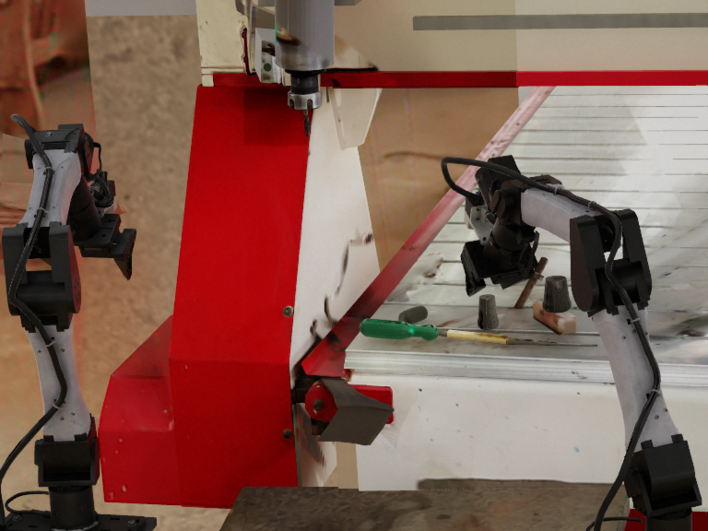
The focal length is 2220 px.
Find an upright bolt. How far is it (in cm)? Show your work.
Location: (523, 300)
Endpoints: (519, 308), (547, 259)
Apparent size = √((547 - 519)² + (308 - 259)²) = 56 px
Real size ≈ 9.1 cm
Depth = focal length · real size / apparent size = 2220 · 9.1 / 56 = 360.8 cm
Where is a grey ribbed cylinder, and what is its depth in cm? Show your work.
Location: (487, 322)
Endpoints: (488, 294), (488, 329)
Apparent size = 329 - 294 = 35 px
Real size ≈ 5.5 cm
Depth = focal length · real size / apparent size = 2220 · 5.5 / 35 = 348.9 cm
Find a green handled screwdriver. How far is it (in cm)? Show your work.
Location: (368, 330)
Endpoints: (359, 327), (597, 346)
Apparent size = √((597 - 359)² + (346 - 327)²) = 239 px
Real size ≈ 36.6 cm
Depth = focal length · real size / apparent size = 2220 · 36.6 / 239 = 340.0 cm
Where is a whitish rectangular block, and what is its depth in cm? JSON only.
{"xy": [552, 321], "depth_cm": 341.1}
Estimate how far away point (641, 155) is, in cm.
443.1
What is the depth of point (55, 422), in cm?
310.4
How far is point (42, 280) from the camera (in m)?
3.000
